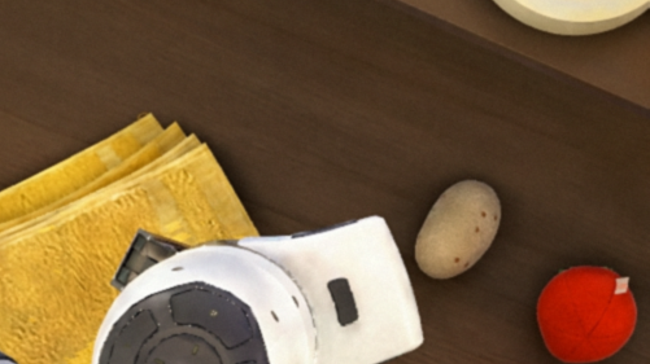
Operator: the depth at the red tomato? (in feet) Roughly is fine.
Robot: About 5 feet
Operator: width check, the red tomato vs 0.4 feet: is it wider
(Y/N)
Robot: N
